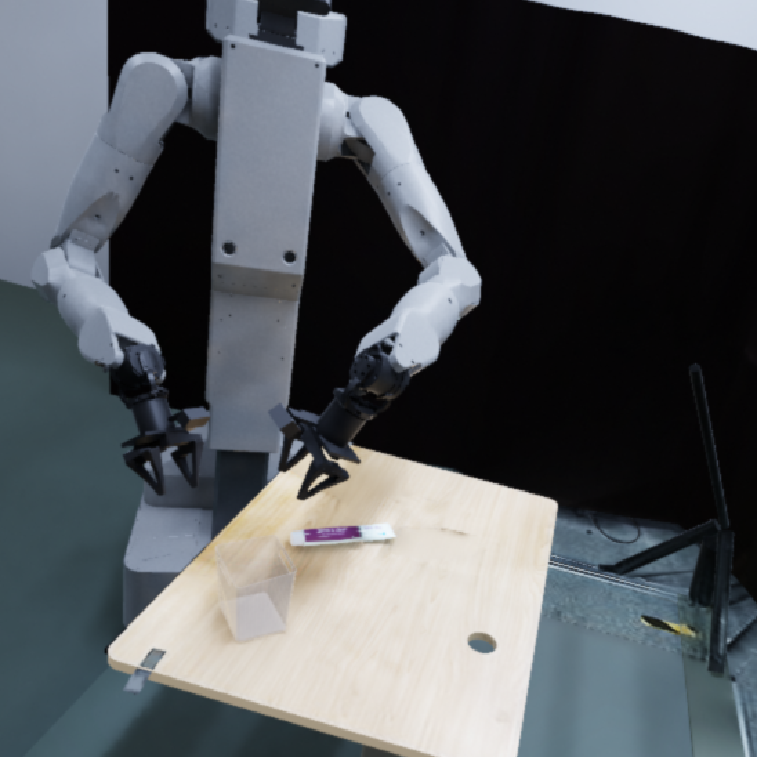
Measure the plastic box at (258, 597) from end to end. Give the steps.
Real size ~ 15.1 cm
Edge pixels: (248, 538), (266, 635)
Size in the image = sqrt((266 - 248)**2 + (635 - 538)**2) = 99 px
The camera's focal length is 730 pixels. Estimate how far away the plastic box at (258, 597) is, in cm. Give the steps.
Distance from the camera = focal length * real size / size in the image = 730 * 15.1 / 99 = 111.3 cm
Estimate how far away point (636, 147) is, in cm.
236.1
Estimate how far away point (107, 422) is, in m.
2.78
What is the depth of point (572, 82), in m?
2.35
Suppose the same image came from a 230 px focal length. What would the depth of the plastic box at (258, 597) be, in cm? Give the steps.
Distance from the camera = focal length * real size / size in the image = 230 * 15.1 / 99 = 35.1 cm
